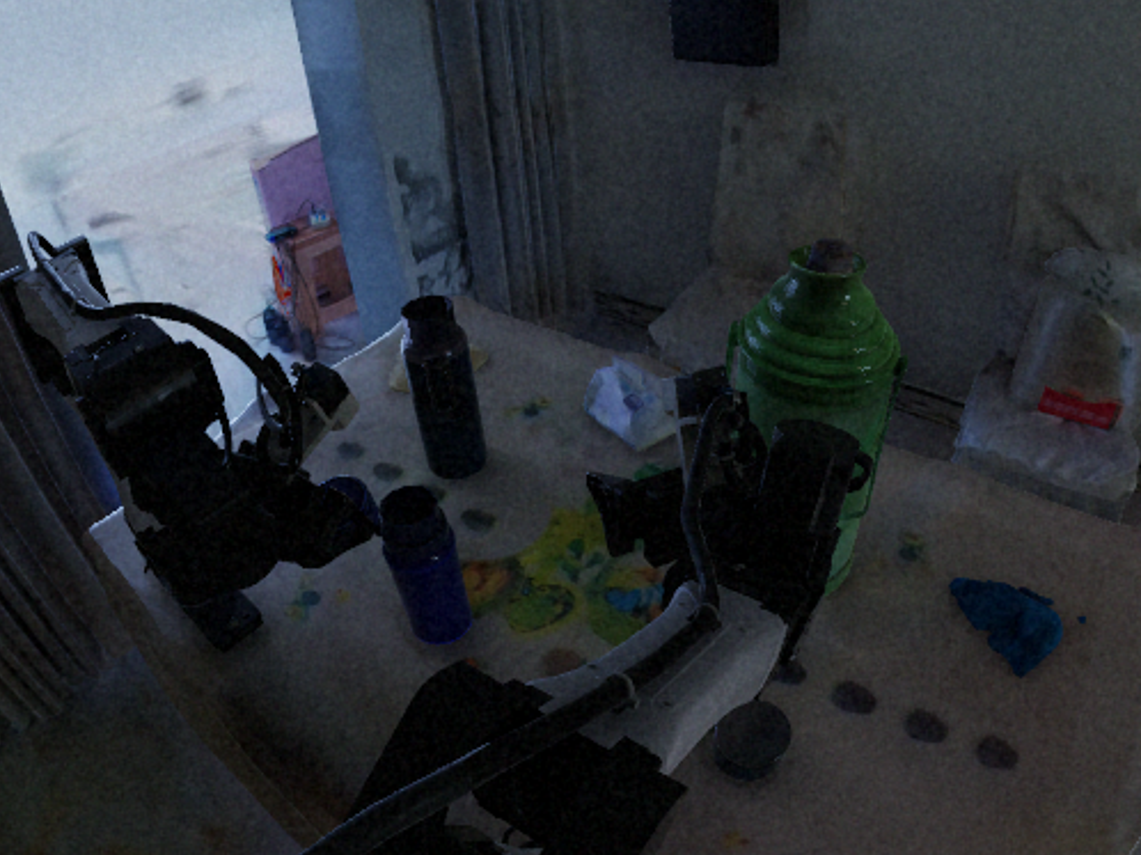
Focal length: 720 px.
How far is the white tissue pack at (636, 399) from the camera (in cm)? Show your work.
True size ≈ 10.1 cm
Opposite edges: (612, 432), (655, 374)
Size in the image = √((655 − 612)² + (432 − 374)²) = 72 px
Depth = focal length × true size ÷ size in the image = 720 × 10.1 ÷ 72 = 101.0 cm
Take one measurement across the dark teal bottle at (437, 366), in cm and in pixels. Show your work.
True size ≈ 24.9 cm
Opposite edges: (425, 295), (458, 478)
Size in the image = √((458 − 425)² + (478 − 295)²) = 186 px
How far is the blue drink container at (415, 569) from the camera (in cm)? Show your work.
True size ≈ 7.0 cm
Opposite edges: (392, 577), (458, 552)
Size in the image = √((458 − 392)² + (577 − 552)²) = 71 px
Depth = focal length × true size ÷ size in the image = 720 × 7.0 ÷ 71 = 71.0 cm
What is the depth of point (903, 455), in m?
0.87
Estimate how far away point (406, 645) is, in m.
0.73
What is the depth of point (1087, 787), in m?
0.43
